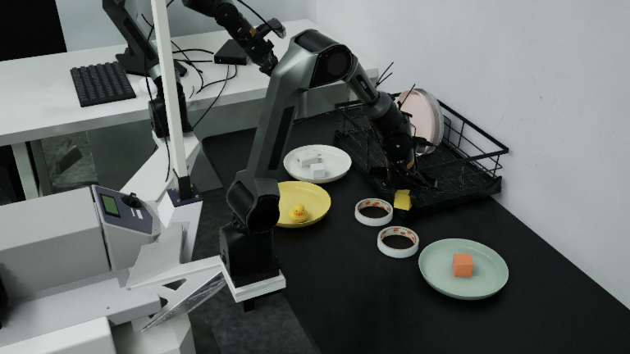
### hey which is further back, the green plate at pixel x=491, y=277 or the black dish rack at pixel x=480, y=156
The black dish rack, it's more distant.

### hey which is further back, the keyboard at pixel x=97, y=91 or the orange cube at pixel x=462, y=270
The keyboard, it's more distant.

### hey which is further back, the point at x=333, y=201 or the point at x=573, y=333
The point at x=333, y=201, it's more distant.

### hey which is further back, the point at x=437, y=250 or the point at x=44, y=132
The point at x=44, y=132, it's more distant.

